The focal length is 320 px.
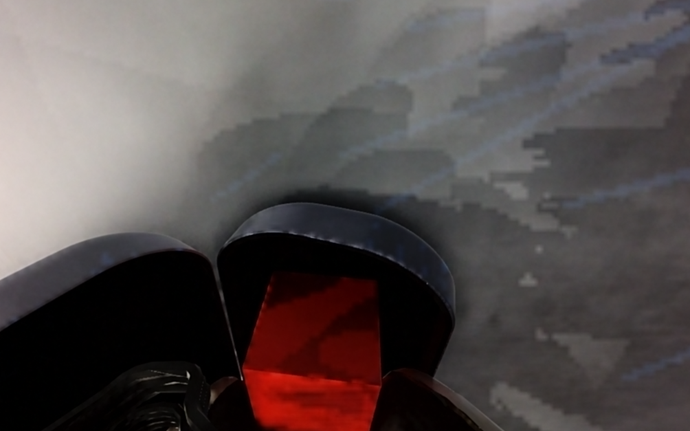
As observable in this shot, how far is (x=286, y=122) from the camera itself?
82mm

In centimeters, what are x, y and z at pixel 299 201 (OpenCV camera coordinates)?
(-1.4, -0.4, 9.6)

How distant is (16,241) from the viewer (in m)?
0.114

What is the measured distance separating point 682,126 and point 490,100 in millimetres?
42

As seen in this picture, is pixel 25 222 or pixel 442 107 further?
pixel 25 222

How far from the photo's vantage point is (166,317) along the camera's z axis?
0.337ft

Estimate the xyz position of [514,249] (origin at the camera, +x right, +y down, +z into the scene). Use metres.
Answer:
(0.050, 0.010, 0.102)

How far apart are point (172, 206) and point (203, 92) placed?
0.133ft

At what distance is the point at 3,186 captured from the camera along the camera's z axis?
0.324 ft

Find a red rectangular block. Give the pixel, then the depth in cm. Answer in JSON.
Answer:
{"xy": [319, 321], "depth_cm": 7.5}

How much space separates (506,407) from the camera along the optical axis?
0.158 metres

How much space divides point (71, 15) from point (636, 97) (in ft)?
0.416

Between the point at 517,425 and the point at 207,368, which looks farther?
the point at 517,425

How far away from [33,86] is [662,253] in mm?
180

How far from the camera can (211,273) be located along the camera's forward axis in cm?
9.0

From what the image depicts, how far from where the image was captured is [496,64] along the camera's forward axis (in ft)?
0.241

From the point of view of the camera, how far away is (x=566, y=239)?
3.90 inches

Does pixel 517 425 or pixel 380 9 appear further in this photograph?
pixel 517 425
